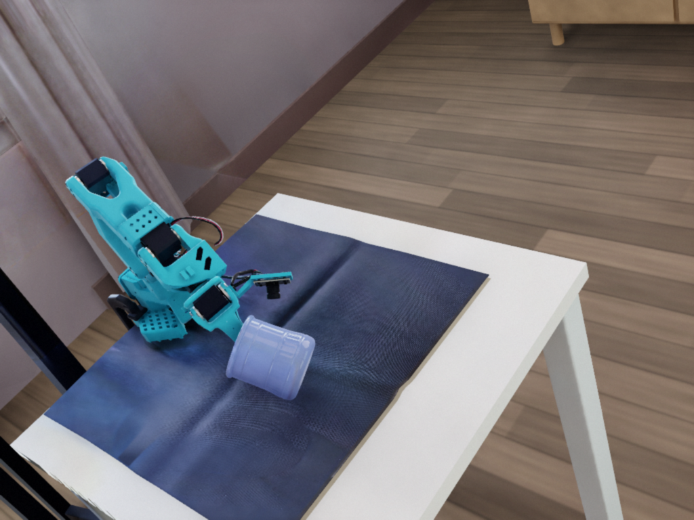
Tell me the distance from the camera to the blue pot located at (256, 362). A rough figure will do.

0.8 meters, roughly.

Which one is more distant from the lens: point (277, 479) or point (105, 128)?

Point (105, 128) is further away.

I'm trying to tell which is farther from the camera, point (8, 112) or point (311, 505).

That's point (8, 112).

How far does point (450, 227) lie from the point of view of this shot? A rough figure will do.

I'd estimate 2.1 meters.

